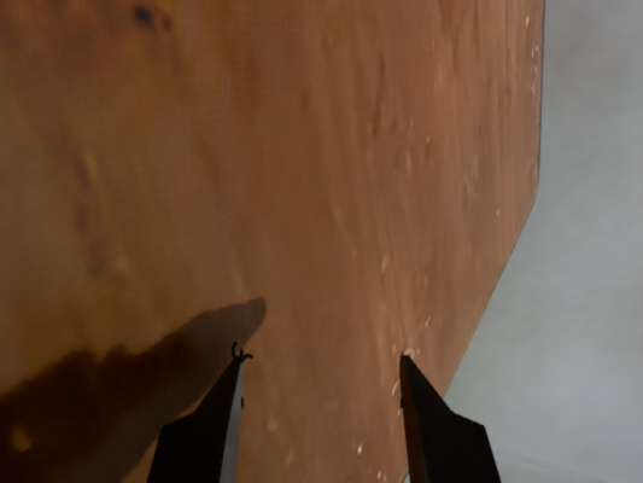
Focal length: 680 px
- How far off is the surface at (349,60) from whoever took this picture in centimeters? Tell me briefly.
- I'd estimate 20.2 cm.
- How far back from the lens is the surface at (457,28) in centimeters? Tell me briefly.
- 27.8 cm from the camera.
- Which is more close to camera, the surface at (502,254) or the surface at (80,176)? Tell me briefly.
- The surface at (80,176) is nearer.
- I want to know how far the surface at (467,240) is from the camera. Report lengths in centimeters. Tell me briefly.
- It's 34.2 cm away.
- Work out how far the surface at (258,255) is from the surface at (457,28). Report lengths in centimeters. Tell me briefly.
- The distance is about 15.3 cm.
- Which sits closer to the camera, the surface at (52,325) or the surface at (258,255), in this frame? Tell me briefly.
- The surface at (52,325) is nearer the lens.
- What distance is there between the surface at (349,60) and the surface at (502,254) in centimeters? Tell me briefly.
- Roughly 24.0 cm in a straight line.
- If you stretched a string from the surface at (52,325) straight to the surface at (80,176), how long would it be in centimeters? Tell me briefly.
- I get 2.7 cm.
